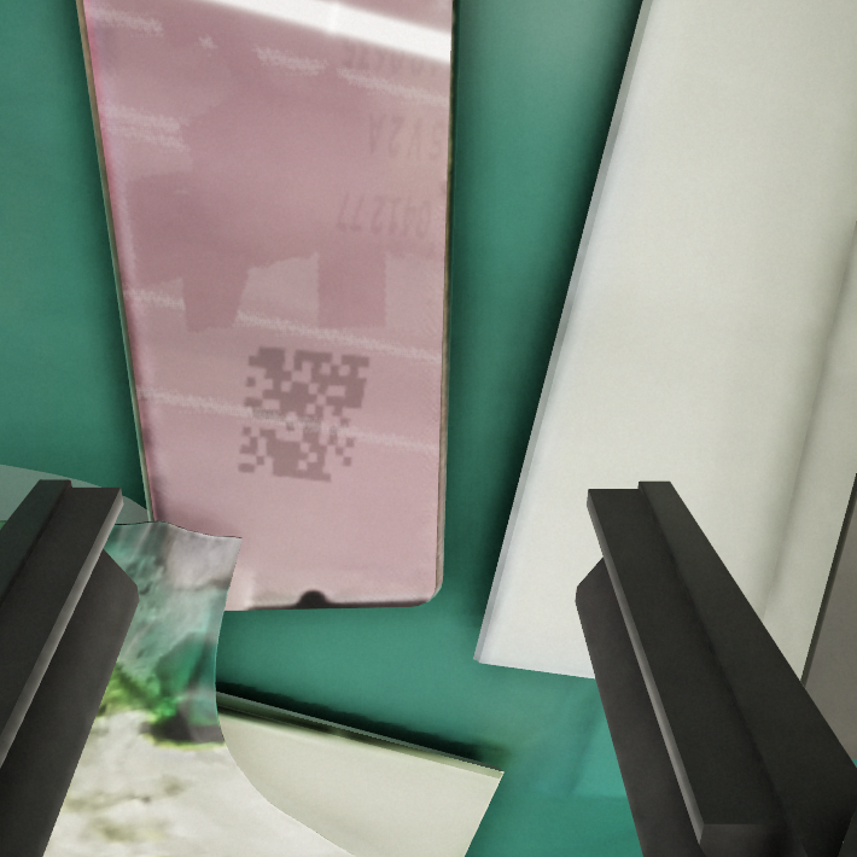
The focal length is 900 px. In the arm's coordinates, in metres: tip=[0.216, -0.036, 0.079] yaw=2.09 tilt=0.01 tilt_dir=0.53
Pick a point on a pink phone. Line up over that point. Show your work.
Pink phone: at (287, 80)
Going straight down, the gripper lands at: (366, 372)
Gap right in the image ≈ -0.014 m
Gap up in the image ≈ 0.059 m
Image right, in the arm's axes = (cos(yaw), sin(yaw)) = (cos(2.09), sin(2.09)) = (-0.496, 0.868)
Image up, in the arm's axes = (-sin(yaw), cos(yaw)) = (-0.868, -0.496)
Move = gap right × image right + gap up × image up = -0.014 × (-0.496, 0.868) + 0.059 × (-0.868, -0.496) = (-0.044, -0.041) m
Goal = tip + move = (0.216, -0.036) + (-0.044, -0.041) = (0.172, -0.077) m
Length of the move = √((-0.044)² + (-0.041)²) = 0.060 m
Lined up to begin with (within 0.02 m)? 0.060 ≥ 0.02, so no
